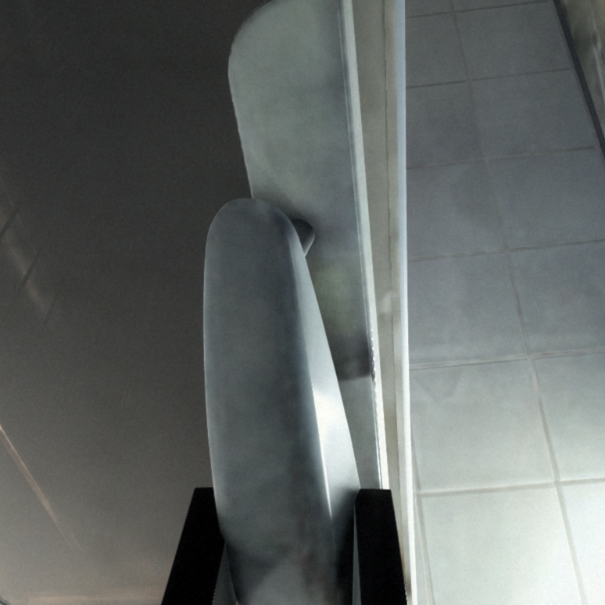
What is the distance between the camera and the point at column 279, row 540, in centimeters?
10.1 cm
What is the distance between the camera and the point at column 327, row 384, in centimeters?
9.8 cm
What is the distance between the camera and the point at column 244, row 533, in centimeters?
10.3 cm
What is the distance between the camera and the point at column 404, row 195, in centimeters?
15.1 cm
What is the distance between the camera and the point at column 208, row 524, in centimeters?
11.0 cm
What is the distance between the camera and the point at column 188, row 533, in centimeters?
10.8 cm
